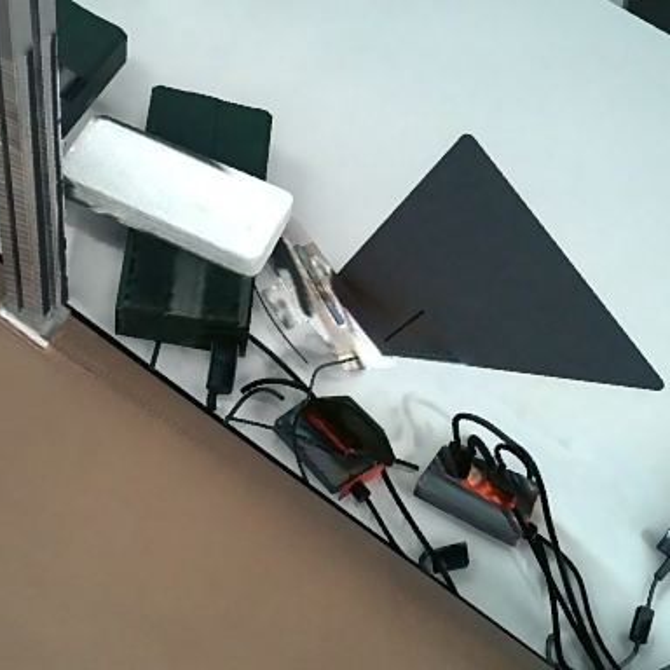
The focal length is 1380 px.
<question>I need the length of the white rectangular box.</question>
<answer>Estimated 0.7 feet.</answer>
